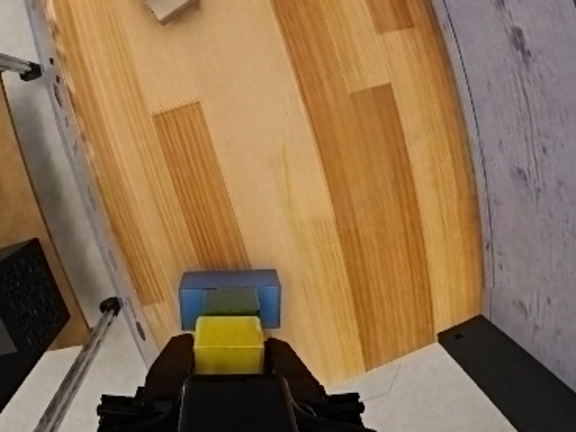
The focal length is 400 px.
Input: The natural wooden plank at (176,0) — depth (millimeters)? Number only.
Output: 201
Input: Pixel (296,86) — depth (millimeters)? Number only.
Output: 238
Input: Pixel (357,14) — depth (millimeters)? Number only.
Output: 234
